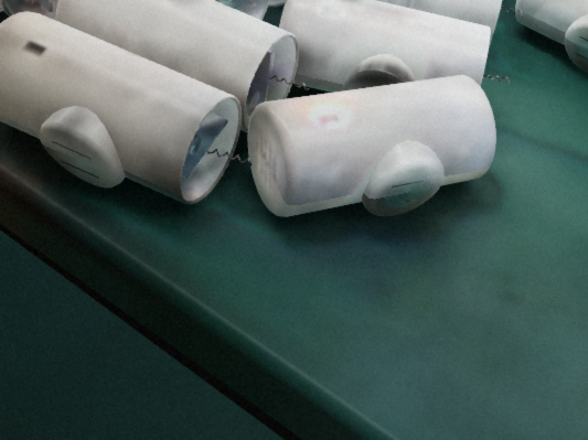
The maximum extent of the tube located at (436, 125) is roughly 9.9 centimetres.
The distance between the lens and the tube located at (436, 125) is 37.7 centimetres.
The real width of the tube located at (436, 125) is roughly 5.1 centimetres.
